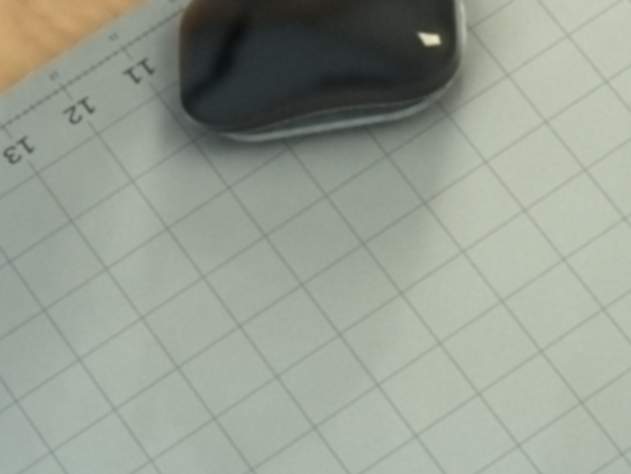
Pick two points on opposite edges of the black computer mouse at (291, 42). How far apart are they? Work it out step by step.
Physical size ≈ 10.4 cm
Opposite edges: (178, 61), (465, 15)
Size in the image = √((465 - 178)² + (61 - 15)²) = 291 px
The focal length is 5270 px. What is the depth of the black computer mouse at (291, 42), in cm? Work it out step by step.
Depth = focal length × physical size / size in the image = 5270 × 10.4 / 291 = 188.3 cm
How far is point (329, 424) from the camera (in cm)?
177.4
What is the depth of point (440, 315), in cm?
179.1
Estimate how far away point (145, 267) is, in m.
1.825
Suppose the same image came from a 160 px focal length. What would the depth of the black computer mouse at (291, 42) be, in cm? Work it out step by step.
Depth = focal length × physical size / size in the image = 160 × 10.4 / 291 = 5.7 cm
